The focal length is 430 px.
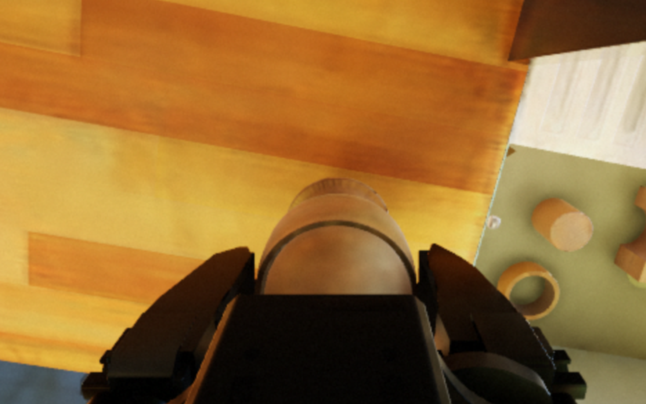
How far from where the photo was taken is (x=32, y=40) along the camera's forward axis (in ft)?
0.64

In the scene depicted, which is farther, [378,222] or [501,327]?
[378,222]

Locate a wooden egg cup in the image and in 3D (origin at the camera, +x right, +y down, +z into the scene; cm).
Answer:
[310,206], at (-0.3, 0.1, 12.8)

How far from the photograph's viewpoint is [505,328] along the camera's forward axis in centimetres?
8.7

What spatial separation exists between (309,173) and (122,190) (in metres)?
0.09

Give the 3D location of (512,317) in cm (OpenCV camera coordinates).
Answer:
(4.0, 2.4, 9.0)

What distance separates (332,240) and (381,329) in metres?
0.06

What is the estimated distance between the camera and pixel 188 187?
0.21 m

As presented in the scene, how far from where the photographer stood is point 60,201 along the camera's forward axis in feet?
0.71

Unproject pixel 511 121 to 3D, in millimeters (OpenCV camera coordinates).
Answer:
(88, -38, 194)

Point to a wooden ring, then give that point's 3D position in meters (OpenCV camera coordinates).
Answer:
(513, 274), at (0.138, 0.052, 0.306)

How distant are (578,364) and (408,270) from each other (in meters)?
0.28

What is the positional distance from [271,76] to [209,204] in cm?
6.9

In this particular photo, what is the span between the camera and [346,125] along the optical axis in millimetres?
198

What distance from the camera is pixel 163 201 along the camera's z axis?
0.21m

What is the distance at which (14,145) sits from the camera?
210 mm

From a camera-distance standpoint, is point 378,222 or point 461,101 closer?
point 378,222

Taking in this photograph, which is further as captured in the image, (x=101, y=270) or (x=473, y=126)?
(x=101, y=270)

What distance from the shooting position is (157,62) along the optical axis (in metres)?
0.19
